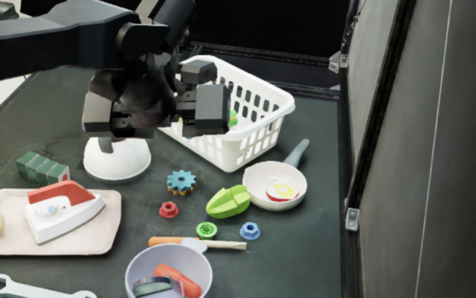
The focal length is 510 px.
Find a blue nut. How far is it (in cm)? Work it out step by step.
Pixel: (253, 232)
Endpoints: (240, 230), (259, 230)
Size in pixels = 259 − 240 = 19 px
Actual size ≈ 3.3 cm
Depth = focal length × actual size ÷ size in pixels = 510 × 3.3 ÷ 19 = 88.6 cm
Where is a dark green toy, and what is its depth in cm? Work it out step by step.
Pixel: (27, 159)
Endpoints: (19, 176), (30, 151)
Size in pixels = √((30 − 19)² + (176 − 151)²) = 27 px
Actual size ≈ 5.0 cm
Depth = focal length × actual size ÷ size in pixels = 510 × 5.0 ÷ 27 = 94.4 cm
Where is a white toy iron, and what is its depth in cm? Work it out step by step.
Pixel: (56, 216)
Endpoints: (26, 222), (93, 193)
Size in pixels = √((93 − 26)² + (222 − 193)²) = 73 px
Actual size ≈ 11.3 cm
Depth = focal length × actual size ÷ size in pixels = 510 × 11.3 ÷ 73 = 78.9 cm
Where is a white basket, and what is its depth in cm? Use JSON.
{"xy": [227, 159], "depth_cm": 95.3}
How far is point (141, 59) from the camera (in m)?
0.538
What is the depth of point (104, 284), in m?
0.758
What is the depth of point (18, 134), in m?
1.041
